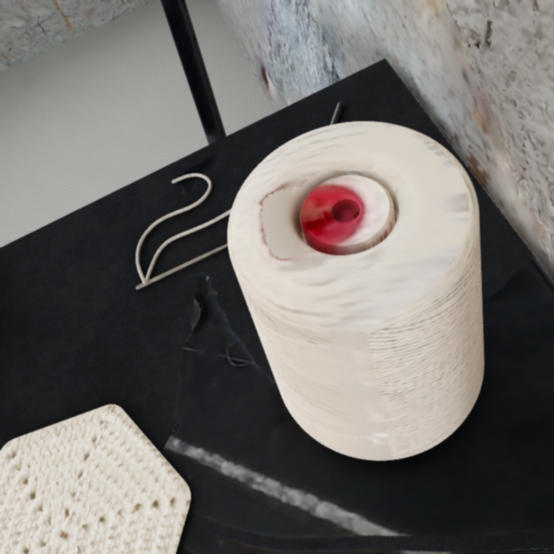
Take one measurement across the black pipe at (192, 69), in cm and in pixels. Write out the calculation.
Real size ≈ 2.5 cm
Opposite edges: (184, 72), (205, 65)
Apparent size = √((205 − 184)² + (72 − 65)²) = 22 px
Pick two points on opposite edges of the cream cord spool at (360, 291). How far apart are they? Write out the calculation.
Real size ≈ 9.4 cm
Opposite edges: (243, 295), (481, 287)
Apparent size = √((481 − 243)² + (295 − 287)²) = 238 px
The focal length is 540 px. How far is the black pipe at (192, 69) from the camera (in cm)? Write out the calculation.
Distance = focal length × real size / apparent size = 540 × 2.5 / 22 = 61.4 cm
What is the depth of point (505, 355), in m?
0.34
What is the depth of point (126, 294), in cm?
42.7
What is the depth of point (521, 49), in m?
0.30
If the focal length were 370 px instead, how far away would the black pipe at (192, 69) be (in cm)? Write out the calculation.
Distance = focal length × real size / apparent size = 370 × 2.5 / 22 = 42.0 cm
